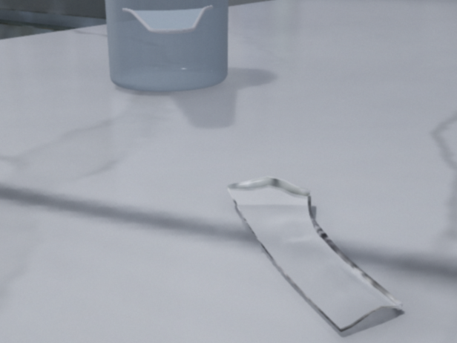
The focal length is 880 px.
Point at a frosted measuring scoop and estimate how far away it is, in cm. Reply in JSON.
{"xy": [162, 26], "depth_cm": 26.9}
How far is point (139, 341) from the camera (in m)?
0.138
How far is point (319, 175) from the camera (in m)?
0.219
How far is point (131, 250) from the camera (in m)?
0.175
